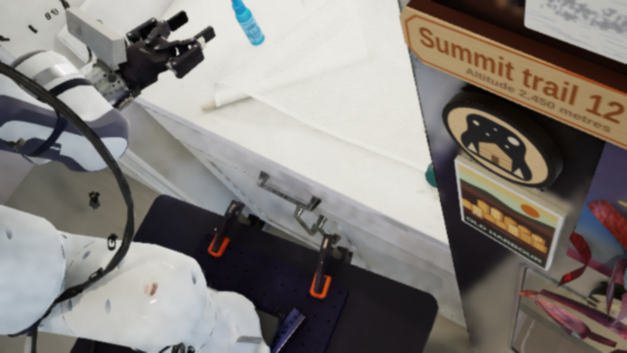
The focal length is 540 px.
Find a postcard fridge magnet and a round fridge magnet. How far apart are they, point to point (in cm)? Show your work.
Postcard fridge magnet: at (494, 200), depth ≈ 31.1 cm
Round fridge magnet: at (537, 157), depth ≈ 22.9 cm
Offset across the image ≈ 2.4 cm
Depth offset = 31.1 - 22.9 = 8.2 cm
Total distance = √(offset across the image² + depth offset²) = √(2.4² + 8.2²) = 8.5 cm
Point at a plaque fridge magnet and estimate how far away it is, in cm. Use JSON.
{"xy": [602, 117], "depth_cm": 18.0}
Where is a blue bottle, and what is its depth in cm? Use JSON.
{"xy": [247, 16], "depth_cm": 100.2}
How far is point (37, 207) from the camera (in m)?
2.31
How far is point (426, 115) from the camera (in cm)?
29.2
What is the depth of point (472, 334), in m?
0.83
